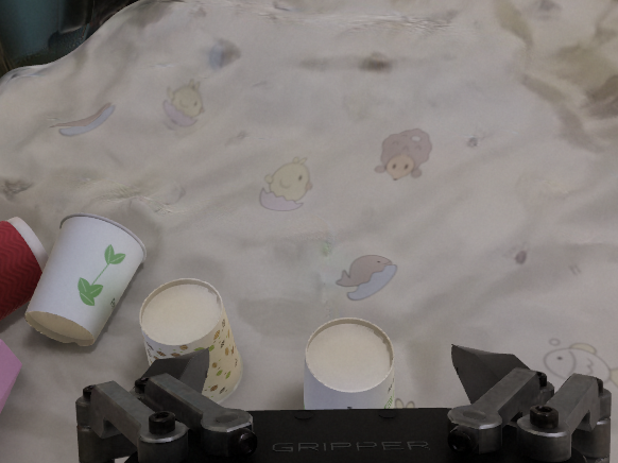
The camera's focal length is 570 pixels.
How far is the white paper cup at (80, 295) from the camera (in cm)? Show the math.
Physical size ≈ 10.2 cm
Opposite edges: (63, 342), (111, 219)
Size in the image = √((111 - 63)² + (342 - 219)²) = 132 px
Distance from the camera = focal length · physical size / size in the image = 570 · 10.2 / 132 = 44.0 cm
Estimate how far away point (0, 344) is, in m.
0.385
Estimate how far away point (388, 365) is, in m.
0.328
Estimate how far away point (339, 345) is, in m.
0.338
